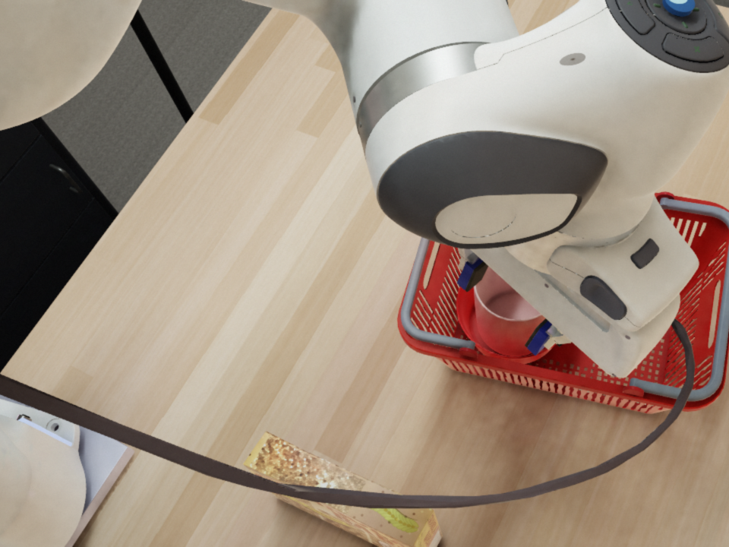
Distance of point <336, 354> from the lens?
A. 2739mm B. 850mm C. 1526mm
B.
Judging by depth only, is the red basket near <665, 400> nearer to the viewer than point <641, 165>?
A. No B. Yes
A.
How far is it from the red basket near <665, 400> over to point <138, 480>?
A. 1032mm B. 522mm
B.
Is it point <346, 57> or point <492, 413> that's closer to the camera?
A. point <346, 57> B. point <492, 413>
A.
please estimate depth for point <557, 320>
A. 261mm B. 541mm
B.
